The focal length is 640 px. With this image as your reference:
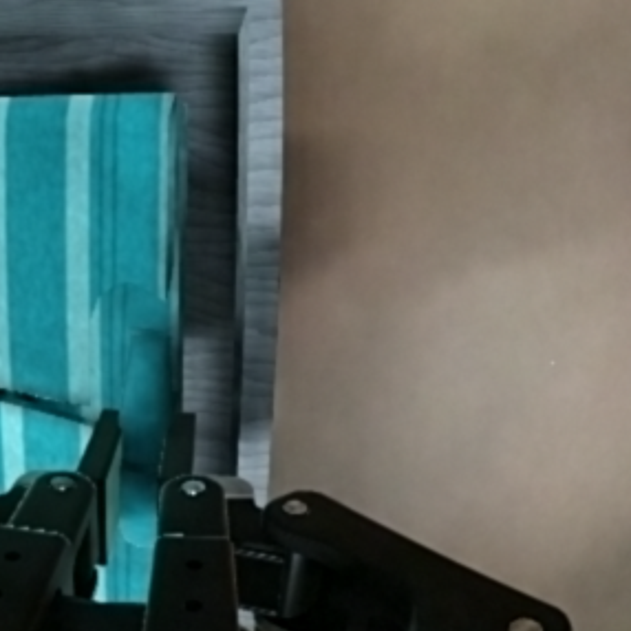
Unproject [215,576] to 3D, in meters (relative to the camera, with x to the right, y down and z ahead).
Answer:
(-0.012, 0.036, 0.084)

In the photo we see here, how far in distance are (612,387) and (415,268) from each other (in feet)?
0.314

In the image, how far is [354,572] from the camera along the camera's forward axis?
0.100 meters

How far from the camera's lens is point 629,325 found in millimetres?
221

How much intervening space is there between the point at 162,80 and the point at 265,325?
2.97 inches

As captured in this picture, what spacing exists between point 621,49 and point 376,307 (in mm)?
124

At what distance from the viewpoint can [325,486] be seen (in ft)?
0.698

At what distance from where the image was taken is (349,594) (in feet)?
0.369

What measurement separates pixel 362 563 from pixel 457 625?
0.021 metres

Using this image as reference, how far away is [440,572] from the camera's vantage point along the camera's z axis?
95 mm

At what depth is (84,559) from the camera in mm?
112

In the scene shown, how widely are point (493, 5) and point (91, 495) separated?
17.8 cm

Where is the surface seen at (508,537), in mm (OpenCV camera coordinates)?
(76, 86, 234)

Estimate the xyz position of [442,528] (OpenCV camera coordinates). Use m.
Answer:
(0.048, 0.078, 0.226)

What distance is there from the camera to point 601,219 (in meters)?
0.209

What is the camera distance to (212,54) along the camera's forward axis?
168 mm

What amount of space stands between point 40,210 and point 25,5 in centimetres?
5.3

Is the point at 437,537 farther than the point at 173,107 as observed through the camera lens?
Yes

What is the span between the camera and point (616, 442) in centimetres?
23.3
